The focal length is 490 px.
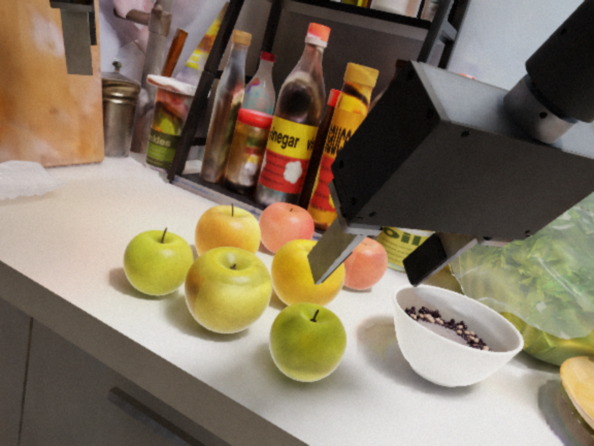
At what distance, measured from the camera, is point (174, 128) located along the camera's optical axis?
88.7cm

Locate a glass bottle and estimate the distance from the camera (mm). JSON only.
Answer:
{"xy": [218, 126], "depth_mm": 837}

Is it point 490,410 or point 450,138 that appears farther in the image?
point 490,410

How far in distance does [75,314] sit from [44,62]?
1.534ft

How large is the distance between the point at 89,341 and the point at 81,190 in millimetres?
340

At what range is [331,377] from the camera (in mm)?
429

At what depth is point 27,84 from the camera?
2.340ft

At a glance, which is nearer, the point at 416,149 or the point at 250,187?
the point at 416,149

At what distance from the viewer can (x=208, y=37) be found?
0.868 m

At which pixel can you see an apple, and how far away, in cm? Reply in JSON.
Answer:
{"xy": [233, 285], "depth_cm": 41.6}

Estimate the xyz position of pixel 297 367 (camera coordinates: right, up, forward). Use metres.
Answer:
(0.001, -0.113, 0.390)

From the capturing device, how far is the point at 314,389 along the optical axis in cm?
40.6

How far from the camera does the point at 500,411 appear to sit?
44.5cm

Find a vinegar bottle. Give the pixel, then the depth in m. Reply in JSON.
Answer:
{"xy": [300, 130], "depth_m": 0.768}

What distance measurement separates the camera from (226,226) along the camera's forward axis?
0.541 metres

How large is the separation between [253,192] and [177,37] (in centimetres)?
36.7

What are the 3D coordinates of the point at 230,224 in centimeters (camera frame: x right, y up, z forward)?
(-7.3, -0.2, 54.2)

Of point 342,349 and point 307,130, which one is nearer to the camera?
point 342,349

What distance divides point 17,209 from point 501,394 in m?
0.576

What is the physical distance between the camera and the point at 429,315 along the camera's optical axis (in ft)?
1.699
